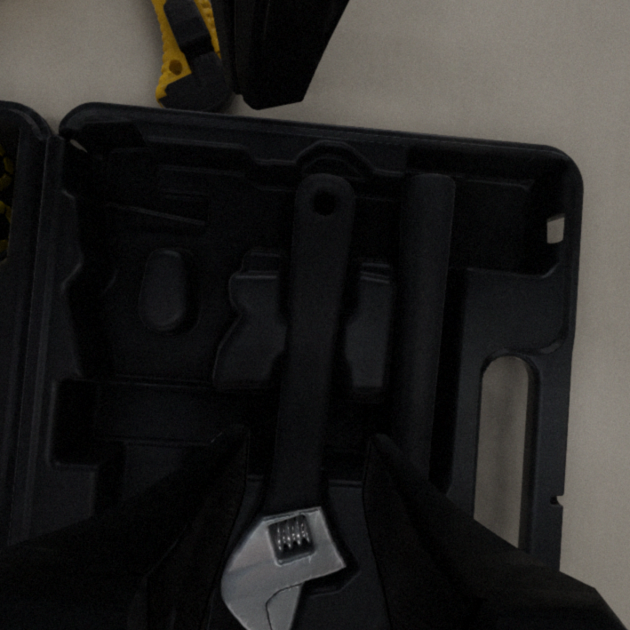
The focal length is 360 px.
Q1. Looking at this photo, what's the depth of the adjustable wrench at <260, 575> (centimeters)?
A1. Close to 14.5 cm.

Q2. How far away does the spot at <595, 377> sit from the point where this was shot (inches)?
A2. Maybe 7.0 in.

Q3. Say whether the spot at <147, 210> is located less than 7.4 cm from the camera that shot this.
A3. no

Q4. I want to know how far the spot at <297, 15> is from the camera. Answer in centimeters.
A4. The camera is 9.2 cm from the spot at <297, 15>.

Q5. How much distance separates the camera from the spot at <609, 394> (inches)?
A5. It's 7.0 in away.

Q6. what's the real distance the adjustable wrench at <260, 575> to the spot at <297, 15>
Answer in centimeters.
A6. 18.7 cm

